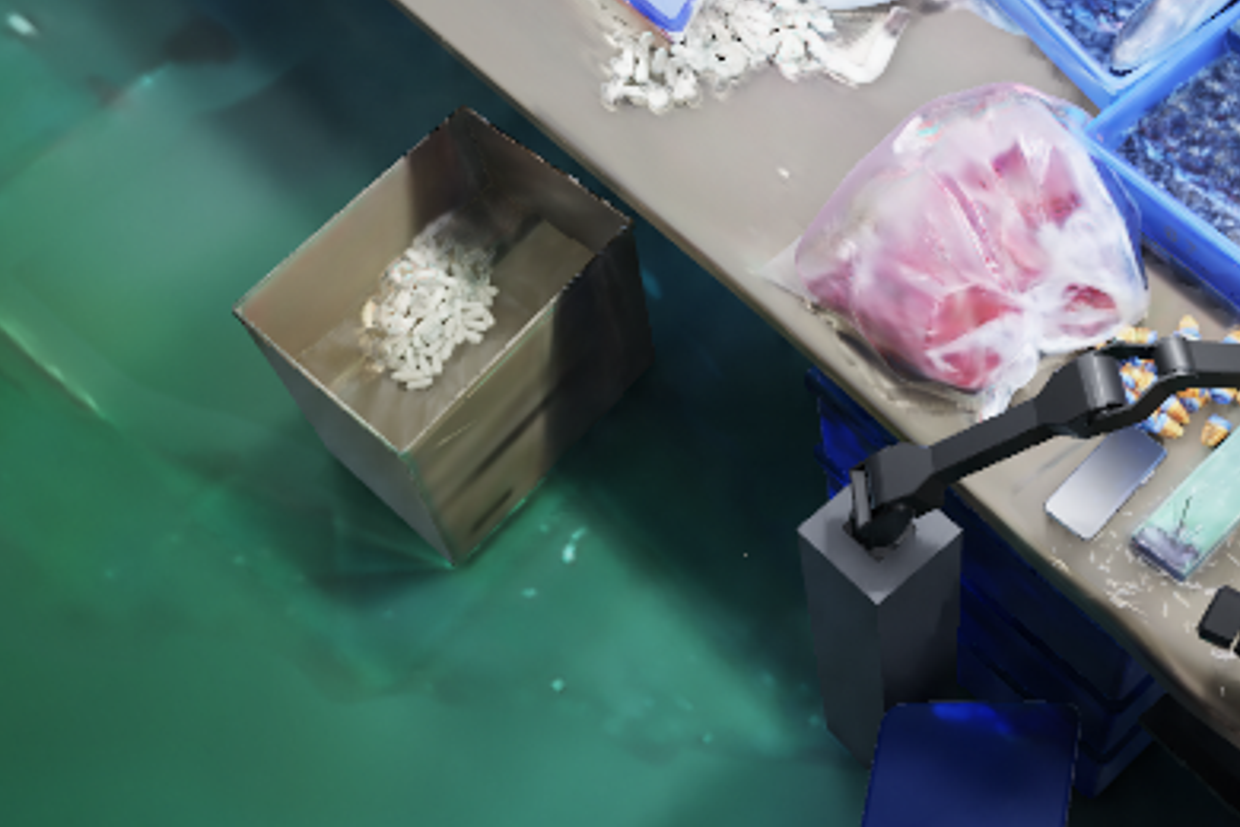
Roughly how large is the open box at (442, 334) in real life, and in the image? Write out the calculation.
Actual span ≈ 62.7 cm
Edge pixels: (330, 452), (584, 187)
Apparent span = √((584 − 330)² + (452 − 187)²) = 367 px
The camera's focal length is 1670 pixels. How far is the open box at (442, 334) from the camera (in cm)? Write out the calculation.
Distance = focal length × actual span ÷ apparent span = 1670 × 62.7 ÷ 367 = 285.3 cm
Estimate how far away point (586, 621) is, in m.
2.78
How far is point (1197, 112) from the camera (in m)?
2.17
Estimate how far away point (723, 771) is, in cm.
262.0
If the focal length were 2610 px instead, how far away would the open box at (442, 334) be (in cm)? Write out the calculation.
Distance = focal length × actual span ÷ apparent span = 2610 × 62.7 ÷ 367 = 445.9 cm
